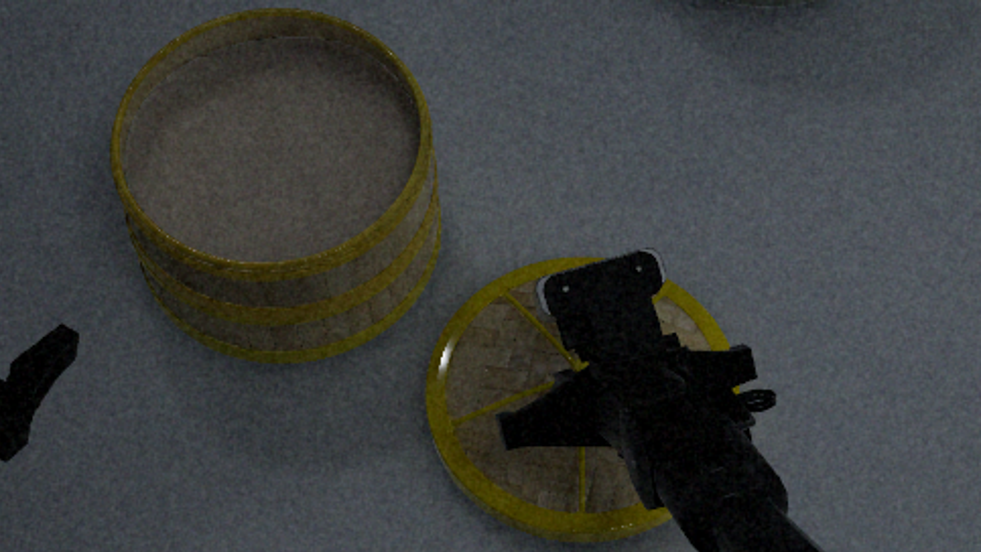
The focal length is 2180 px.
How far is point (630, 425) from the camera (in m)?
1.172
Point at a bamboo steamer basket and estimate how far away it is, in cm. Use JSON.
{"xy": [317, 277], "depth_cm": 141.7}
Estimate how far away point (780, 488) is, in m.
1.110
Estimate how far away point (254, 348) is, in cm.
149.1
